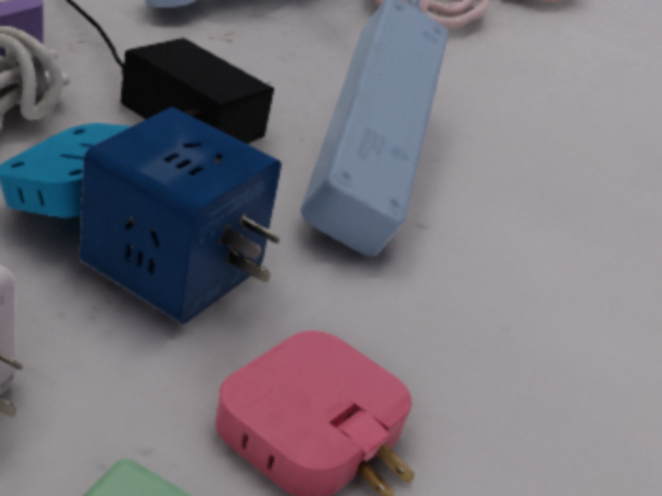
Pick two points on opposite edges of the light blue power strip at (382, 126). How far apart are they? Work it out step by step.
Real span: about 4.9 cm
Opposite edges: (334, 110), (423, 140)
Apparent span = sqrt((423 - 334)^2 + (140 - 110)^2) = 94 px
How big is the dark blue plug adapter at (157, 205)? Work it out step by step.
Real span: about 8.2 cm
Opposite edges: (82, 167), (262, 258)
Apparent span = sqrt((262 - 82)^2 + (258 - 167)^2) = 202 px
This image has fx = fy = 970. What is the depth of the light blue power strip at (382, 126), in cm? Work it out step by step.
Distance from the camera = focal length * real span / apparent span = 970 * 4.9 / 94 = 50.6 cm
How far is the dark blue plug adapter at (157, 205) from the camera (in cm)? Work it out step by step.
Distance from the camera = focal length * real span / apparent span = 970 * 8.2 / 202 = 39.4 cm
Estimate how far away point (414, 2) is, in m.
0.566
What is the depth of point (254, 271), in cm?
40.4
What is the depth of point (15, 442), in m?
0.347
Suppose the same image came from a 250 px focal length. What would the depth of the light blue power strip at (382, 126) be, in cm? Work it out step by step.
Distance from the camera = focal length * real span / apparent span = 250 * 4.9 / 94 = 13.0 cm
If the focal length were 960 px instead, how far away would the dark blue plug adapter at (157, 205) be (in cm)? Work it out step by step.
Distance from the camera = focal length * real span / apparent span = 960 * 8.2 / 202 = 39.0 cm
